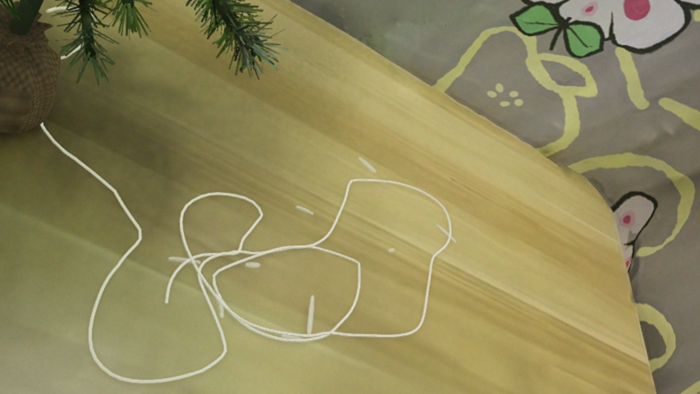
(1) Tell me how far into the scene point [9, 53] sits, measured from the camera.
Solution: 41.4 cm
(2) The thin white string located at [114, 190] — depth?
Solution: 46.4 cm
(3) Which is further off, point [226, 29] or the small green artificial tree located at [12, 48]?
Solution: the small green artificial tree located at [12, 48]
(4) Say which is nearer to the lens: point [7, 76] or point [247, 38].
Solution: point [247, 38]
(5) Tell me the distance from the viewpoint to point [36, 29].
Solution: 41.9 cm
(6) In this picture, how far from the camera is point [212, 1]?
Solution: 34.0 cm
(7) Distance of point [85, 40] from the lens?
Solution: 37.3 cm
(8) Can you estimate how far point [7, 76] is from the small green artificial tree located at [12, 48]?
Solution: 1.8 cm
